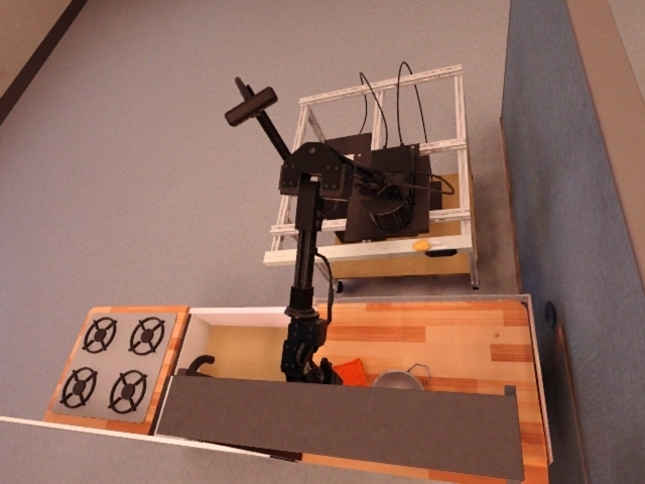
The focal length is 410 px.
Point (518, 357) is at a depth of 68 cm.
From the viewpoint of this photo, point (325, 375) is 63 cm away.
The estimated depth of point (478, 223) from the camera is 138 cm.
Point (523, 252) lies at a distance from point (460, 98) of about 44 cm.
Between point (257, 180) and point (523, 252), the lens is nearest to point (523, 252).
